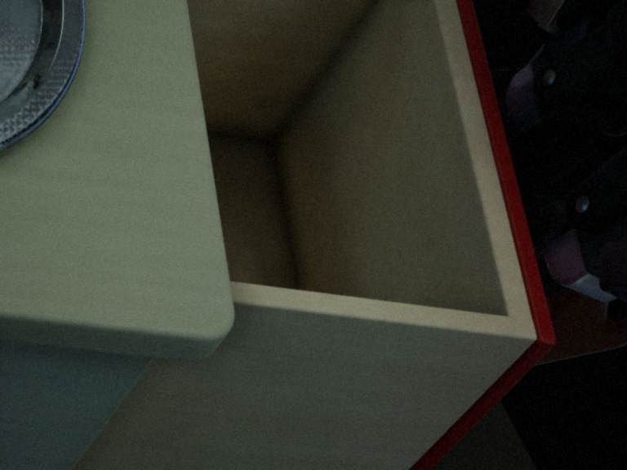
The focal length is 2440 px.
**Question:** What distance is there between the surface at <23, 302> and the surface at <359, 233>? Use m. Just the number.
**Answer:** 0.151

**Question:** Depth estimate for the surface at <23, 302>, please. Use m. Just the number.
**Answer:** 0.437

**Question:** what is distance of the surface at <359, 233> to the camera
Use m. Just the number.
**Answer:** 0.573

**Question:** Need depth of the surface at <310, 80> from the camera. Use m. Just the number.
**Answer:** 0.602

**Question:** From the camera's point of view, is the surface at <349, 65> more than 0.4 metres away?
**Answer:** Yep

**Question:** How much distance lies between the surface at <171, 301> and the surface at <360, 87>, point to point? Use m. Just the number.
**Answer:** 0.143

